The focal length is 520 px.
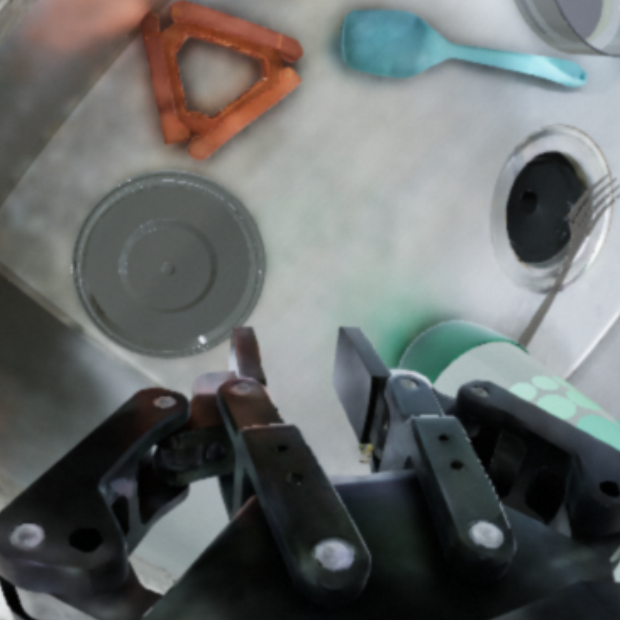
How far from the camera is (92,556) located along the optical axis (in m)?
0.067

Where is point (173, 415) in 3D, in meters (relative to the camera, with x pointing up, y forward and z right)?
(-0.023, 0.107, -0.029)

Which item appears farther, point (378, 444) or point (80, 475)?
point (378, 444)

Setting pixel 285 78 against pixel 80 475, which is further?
pixel 285 78

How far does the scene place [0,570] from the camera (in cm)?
6.5

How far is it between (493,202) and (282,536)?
295 millimetres

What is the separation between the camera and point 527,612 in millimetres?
41

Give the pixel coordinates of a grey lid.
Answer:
[170,265]

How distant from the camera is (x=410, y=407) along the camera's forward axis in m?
0.119

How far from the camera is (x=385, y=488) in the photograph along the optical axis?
9.5 cm

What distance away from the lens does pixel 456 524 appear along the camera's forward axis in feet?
0.255

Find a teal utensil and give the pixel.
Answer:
(363, 33)

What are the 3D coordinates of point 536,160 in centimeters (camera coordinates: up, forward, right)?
(10.5, 34.4, 16.9)

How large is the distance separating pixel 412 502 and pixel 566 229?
34.3 centimetres

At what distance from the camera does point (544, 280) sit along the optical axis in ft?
1.163

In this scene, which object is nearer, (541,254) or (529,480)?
(529,480)

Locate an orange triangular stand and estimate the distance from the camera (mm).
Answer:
(163, 83), 228 mm

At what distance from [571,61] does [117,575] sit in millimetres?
360

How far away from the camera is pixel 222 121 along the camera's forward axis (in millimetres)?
246

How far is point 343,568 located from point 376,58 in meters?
0.262
